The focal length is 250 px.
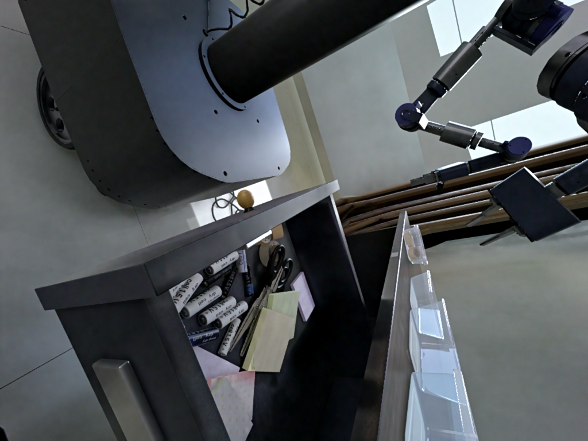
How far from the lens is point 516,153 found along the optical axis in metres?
0.784

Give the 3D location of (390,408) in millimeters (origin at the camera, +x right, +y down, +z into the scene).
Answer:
(107, 209, 281)

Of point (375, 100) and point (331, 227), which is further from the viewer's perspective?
point (375, 100)

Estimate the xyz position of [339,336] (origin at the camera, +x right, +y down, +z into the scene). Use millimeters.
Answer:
(92, 237, 515)

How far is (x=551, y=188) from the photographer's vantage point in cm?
55.6

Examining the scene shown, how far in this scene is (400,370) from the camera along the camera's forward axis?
0.365 metres

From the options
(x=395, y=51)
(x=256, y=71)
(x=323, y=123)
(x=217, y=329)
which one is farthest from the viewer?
(x=323, y=123)

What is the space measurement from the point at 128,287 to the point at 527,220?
30.25 inches

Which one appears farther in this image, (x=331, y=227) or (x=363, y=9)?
(x=363, y=9)

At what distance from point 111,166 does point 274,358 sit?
0.534m

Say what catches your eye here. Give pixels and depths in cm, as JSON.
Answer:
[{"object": "black-handled scissors", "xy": [276, 273], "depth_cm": 38.0}, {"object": "clear container", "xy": [427, 324], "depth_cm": 48.6}, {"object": "pale yellow notepad", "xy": [273, 354], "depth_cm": 35.1}]

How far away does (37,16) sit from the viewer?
545 mm

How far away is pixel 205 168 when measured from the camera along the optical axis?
56.0cm

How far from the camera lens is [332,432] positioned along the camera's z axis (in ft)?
1.410

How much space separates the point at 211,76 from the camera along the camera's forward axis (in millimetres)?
631

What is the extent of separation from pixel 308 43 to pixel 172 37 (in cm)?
30.2

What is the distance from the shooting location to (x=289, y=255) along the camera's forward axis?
1.585 ft

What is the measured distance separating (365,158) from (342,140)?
0.270 metres
